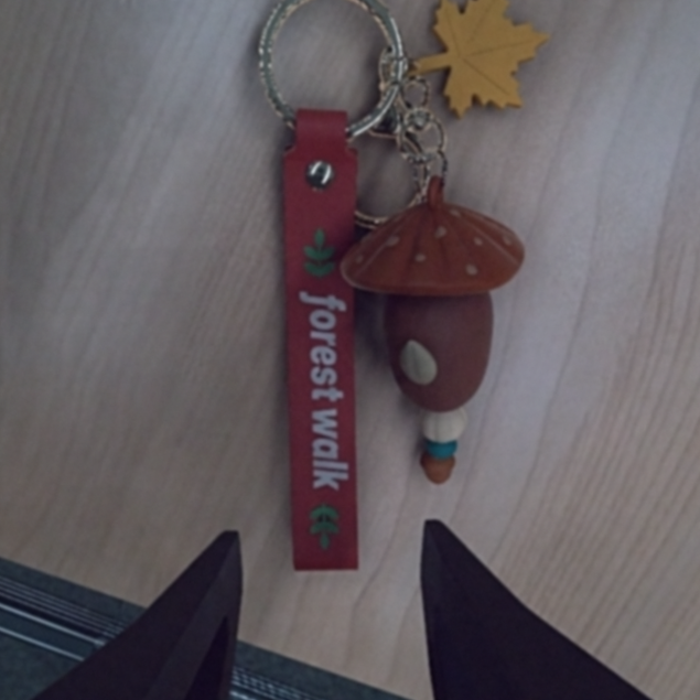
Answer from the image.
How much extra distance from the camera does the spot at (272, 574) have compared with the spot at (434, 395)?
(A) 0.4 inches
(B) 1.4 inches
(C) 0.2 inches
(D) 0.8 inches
B
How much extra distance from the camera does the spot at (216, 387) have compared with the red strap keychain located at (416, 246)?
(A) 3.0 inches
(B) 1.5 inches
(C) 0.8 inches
B
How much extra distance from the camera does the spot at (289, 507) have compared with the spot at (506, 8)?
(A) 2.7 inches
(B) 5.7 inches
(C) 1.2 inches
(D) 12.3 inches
C
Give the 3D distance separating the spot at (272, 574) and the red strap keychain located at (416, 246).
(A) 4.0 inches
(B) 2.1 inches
A
